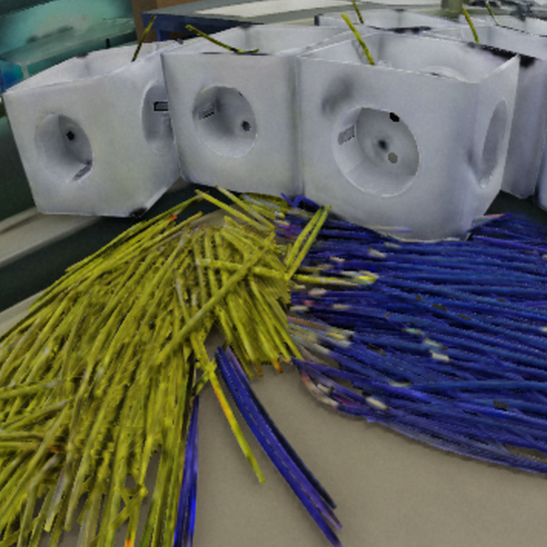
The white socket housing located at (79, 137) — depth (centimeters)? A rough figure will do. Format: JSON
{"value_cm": 23}
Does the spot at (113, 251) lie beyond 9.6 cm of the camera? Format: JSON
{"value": true}
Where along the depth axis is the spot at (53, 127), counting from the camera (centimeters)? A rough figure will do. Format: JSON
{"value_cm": 23}
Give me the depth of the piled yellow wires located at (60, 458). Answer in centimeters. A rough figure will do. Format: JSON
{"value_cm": 12}
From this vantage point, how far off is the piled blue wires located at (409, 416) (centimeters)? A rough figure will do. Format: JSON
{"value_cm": 13}
